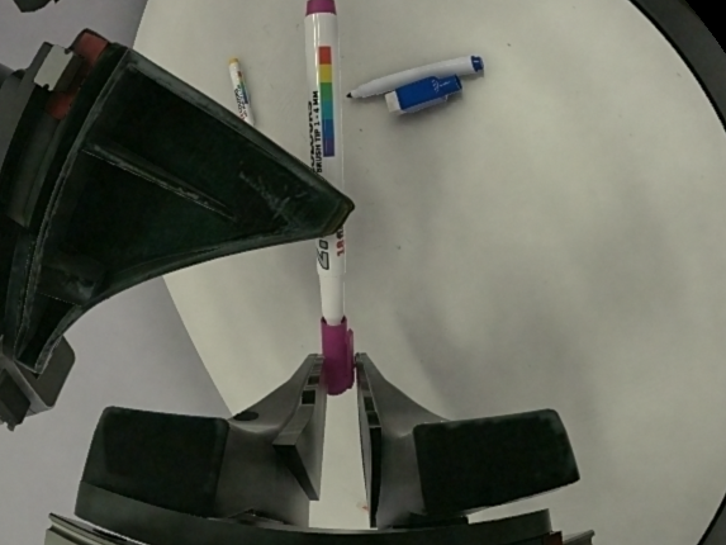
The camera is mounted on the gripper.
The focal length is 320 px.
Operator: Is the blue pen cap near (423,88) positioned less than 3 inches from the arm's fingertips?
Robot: no
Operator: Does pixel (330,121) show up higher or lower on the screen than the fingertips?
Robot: higher
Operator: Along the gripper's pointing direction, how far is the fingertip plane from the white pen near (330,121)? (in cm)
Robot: approx. 1.9 centimeters
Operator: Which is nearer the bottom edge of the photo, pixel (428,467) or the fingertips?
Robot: pixel (428,467)
